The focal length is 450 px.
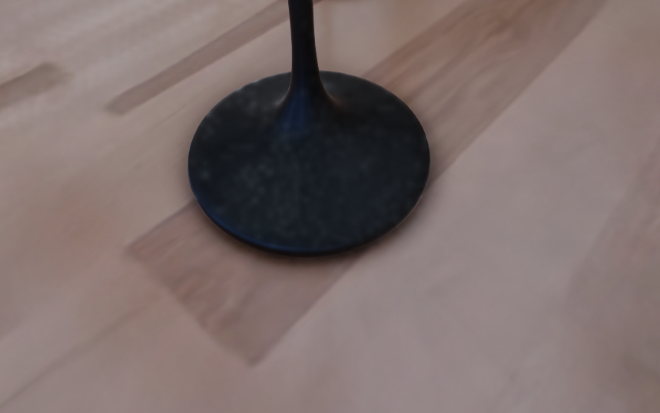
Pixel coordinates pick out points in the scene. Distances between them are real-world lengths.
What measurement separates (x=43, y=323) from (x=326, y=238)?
2.60 inches

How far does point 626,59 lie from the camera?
0.520ft

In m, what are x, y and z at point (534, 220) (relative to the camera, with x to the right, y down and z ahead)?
(0.055, 0.004, 0.118)

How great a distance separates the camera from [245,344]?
100 millimetres

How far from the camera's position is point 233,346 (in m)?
0.10

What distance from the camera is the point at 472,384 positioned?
0.09m

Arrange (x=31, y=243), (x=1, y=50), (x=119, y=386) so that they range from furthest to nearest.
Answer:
(x=1, y=50)
(x=31, y=243)
(x=119, y=386)

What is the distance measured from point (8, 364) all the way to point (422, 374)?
8.8cm

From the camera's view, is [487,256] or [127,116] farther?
[127,116]

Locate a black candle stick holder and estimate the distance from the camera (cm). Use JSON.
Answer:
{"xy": [291, 181], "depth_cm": 11.3}

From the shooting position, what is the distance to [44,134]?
139 millimetres

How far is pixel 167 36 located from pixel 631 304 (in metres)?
0.17

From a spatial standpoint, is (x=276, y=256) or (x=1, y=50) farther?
(x=1, y=50)

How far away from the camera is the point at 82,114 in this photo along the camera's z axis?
0.472 feet

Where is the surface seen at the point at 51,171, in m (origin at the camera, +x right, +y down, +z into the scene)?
(-0.079, -0.010, 0.130)

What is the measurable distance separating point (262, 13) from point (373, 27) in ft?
0.15

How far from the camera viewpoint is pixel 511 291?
0.11m

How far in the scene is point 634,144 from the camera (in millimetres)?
134
